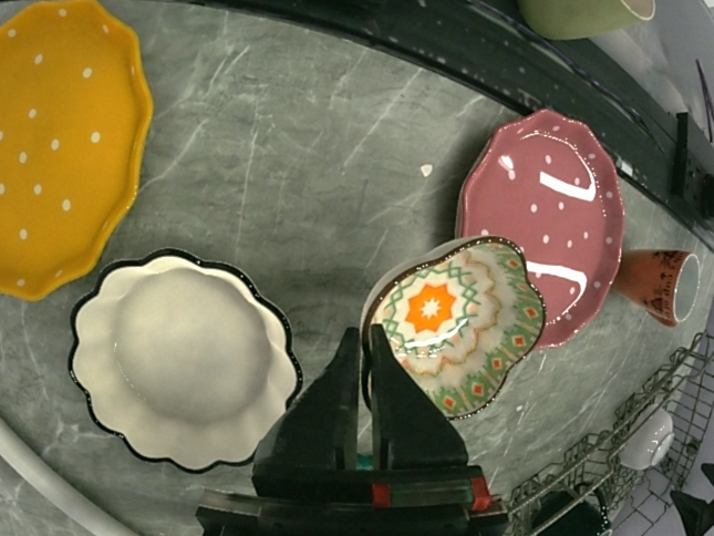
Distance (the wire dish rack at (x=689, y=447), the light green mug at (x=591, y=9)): 0.706 m
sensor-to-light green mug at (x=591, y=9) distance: 0.166 m
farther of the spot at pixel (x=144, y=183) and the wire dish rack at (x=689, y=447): the wire dish rack at (x=689, y=447)
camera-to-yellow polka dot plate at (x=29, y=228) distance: 0.162 m
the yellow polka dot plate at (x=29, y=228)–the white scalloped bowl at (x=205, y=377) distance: 0.158 m
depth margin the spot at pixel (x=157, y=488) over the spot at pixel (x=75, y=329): 0.072 m
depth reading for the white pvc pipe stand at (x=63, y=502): 0.178 m
